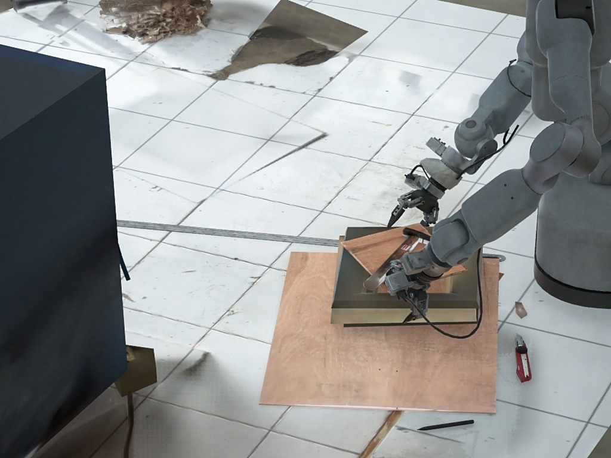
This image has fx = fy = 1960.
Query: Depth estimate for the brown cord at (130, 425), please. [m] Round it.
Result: 4.2 meters
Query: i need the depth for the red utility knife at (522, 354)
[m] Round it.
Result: 4.4 meters
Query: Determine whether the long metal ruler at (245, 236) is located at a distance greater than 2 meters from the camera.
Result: yes
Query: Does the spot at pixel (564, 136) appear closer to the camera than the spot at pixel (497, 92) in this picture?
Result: yes
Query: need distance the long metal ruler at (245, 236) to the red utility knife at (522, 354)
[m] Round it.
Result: 0.9 meters
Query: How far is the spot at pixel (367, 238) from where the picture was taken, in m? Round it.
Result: 4.7 meters
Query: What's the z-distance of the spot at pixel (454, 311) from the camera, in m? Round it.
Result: 4.4 meters
